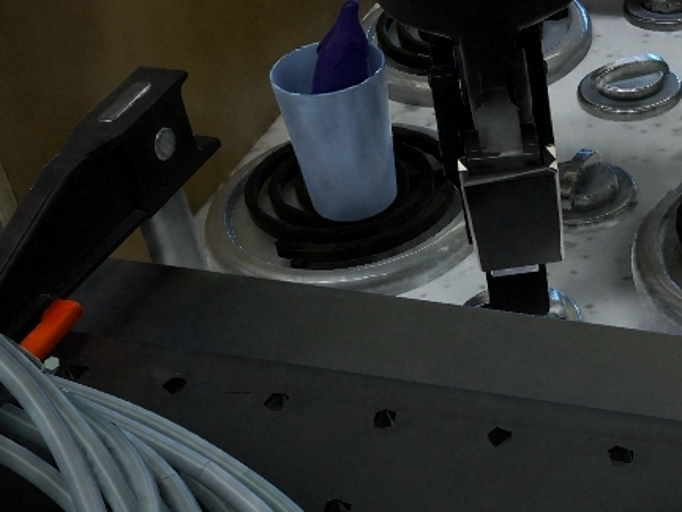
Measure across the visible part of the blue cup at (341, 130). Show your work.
True span: about 4.3 cm
Edge pixels: (288, 136), (391, 126)
Span in pixels = sqrt((391 - 288)^2 + (136 - 126)^2) = 103 px
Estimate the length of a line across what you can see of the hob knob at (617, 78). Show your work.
True span: about 3.6 cm
Edge pixels: (590, 78), (662, 78)
Span in pixels = 662 - 590 = 72 px
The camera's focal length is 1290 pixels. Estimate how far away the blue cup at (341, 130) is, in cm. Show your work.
Depth = focal length * true span / span in pixels = 1290 * 4.3 / 103 = 53.9 cm
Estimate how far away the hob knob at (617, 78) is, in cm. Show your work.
Depth = focal length * true span / span in pixels = 1290 * 3.6 / 72 = 64.5 cm
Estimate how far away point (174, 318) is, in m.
0.32
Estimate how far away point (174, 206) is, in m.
0.34
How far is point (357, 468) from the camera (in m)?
0.26
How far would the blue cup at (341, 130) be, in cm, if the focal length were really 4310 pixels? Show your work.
Depth = focal length * true span / span in pixels = 4310 * 4.3 / 103 = 179.9 cm
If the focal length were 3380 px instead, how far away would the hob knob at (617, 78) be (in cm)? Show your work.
Depth = focal length * true span / span in pixels = 3380 * 3.6 / 72 = 169.0 cm
